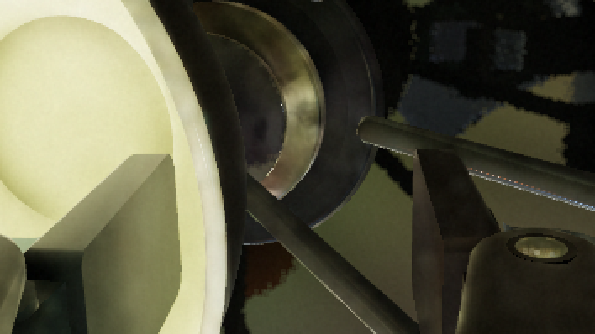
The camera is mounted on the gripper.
From the look of it, point (101,215) is 0.08 m from the camera.
The distance from the camera to point (468,84) comes out to 0.20 m.
The distance from the camera to point (49,235) is 0.08 m.
